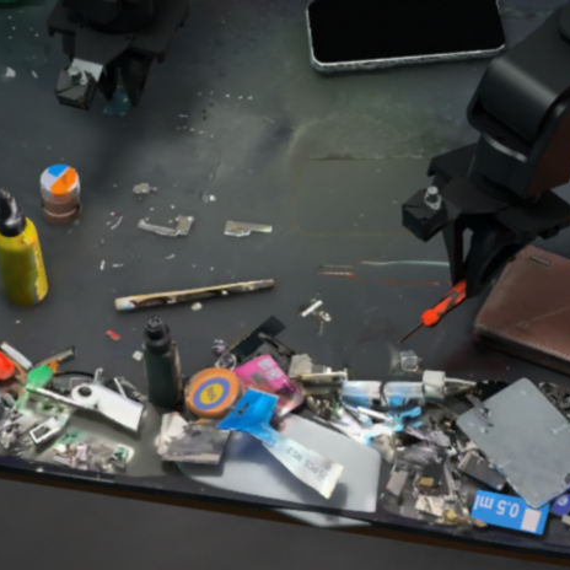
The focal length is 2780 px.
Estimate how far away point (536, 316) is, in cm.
219.7
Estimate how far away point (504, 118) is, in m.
2.058
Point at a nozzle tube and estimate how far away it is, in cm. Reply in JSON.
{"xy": [402, 392], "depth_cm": 216.8}
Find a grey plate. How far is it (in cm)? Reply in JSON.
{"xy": [557, 464], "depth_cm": 212.4}
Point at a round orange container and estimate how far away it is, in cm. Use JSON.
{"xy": [211, 393], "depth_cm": 216.2}
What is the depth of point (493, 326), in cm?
219.4
